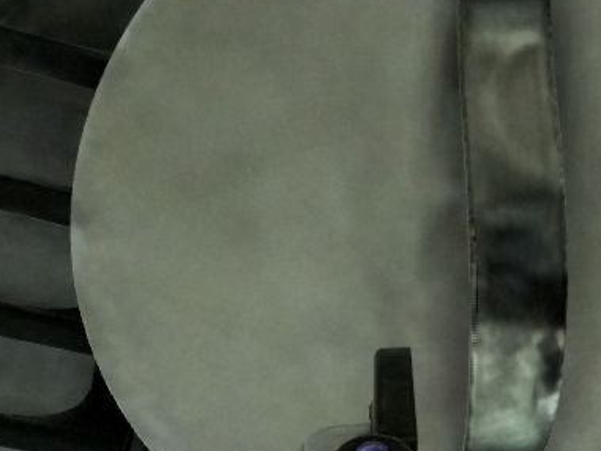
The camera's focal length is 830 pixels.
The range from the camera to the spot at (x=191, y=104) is 18.5 cm.
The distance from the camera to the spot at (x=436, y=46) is 17.8 cm.
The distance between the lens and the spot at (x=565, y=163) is 18.6 cm.
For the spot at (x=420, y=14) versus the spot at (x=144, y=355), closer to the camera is the spot at (x=420, y=14).
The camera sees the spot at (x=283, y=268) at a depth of 19.8 cm.
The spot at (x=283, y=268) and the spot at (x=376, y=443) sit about 8.2 cm from each other.
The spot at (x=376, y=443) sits 12.0 cm from the camera.
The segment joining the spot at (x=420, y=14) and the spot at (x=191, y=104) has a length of 5.3 cm.
